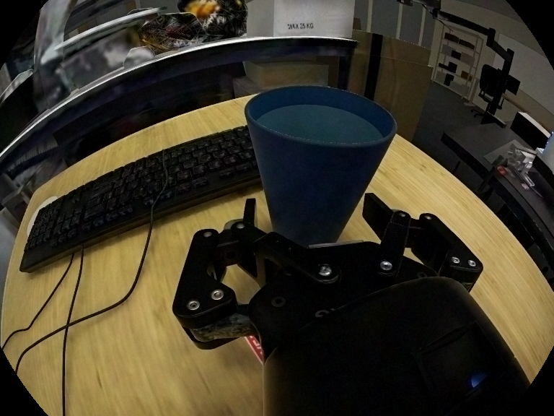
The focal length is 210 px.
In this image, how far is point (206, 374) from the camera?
116 millimetres

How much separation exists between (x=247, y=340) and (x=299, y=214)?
0.331ft

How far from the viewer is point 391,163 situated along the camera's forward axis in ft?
0.901

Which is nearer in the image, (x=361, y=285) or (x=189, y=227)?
(x=361, y=285)

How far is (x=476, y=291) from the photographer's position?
141 millimetres

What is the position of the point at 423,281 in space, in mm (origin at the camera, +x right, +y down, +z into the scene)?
(34, 17, 39)

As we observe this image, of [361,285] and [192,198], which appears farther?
[192,198]

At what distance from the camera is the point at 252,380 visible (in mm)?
115

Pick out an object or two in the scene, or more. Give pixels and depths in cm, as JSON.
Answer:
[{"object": "black keyboard", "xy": [216, 167], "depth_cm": 22.8}, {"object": "blue cup", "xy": [291, 141], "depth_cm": 8.4}]

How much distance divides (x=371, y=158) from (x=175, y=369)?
189 mm

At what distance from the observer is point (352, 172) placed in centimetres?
9.4

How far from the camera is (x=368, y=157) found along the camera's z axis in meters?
0.088

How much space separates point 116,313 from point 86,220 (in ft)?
0.400

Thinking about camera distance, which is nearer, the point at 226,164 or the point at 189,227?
the point at 189,227

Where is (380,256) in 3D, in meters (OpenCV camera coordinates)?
(0.043, 0.020, 0.079)

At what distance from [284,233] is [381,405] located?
0.444ft

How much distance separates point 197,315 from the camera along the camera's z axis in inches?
2.49

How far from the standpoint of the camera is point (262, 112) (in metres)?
0.130
